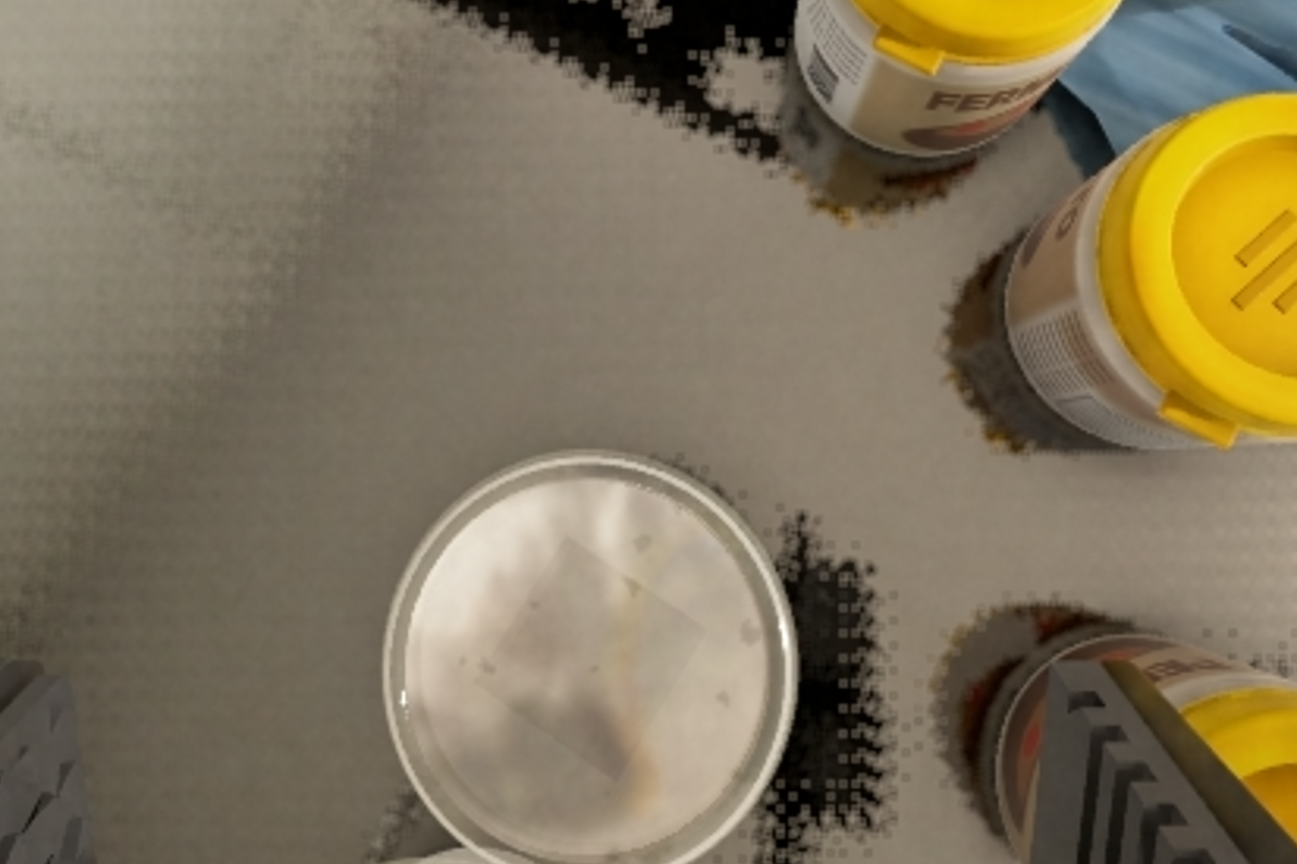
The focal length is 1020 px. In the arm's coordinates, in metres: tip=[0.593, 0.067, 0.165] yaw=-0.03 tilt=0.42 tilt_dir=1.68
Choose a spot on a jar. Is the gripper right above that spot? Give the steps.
Jar: at (1056, 281)
Going straight down, the gripper lands at: (638, 627)
Gap right in the image: about 0.075 m
Gap up in the image: about 0.060 m
Image right, in the arm's axes = (cos(yaw), sin(yaw)) = (cos(-0.03), sin(-0.03)) = (1.000, -0.030)
Image up, in the arm's axes = (-sin(yaw), cos(yaw)) = (0.030, 1.000)
Move = gap right * image right + gap up * image up = 0.075 * (1.000, -0.030) + 0.060 * (0.030, 1.000) = (0.077, 0.058) m
Goal = tip + move = (0.593, 0.067) + (0.077, 0.058) = (0.670, 0.125) m
Length of the move = sqrt(0.077^2 + 0.058^2) = 0.096 m
Lined up (within 0.02 m)? 0.096 >= 0.02, so no
